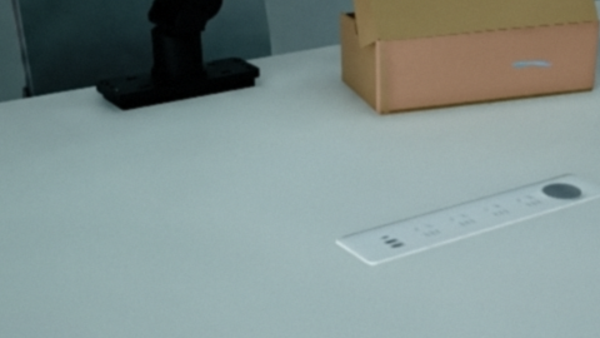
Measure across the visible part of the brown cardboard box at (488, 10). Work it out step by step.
True span ≈ 32.2 cm
Edge pixels: (340, 22), (594, 3)
Span in the image = √((594 - 340)² + (22 - 3)²) = 255 px
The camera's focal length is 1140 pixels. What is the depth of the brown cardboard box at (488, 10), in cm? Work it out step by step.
Distance = focal length × true span / span in the image = 1140 × 32.2 / 255 = 144.0 cm
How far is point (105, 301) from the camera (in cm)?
93.6
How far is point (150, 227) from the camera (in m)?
1.070
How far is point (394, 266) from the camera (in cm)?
100.1
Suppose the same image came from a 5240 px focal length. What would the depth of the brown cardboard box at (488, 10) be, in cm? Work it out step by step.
Distance = focal length × true span / span in the image = 5240 × 32.2 / 255 = 661.7 cm
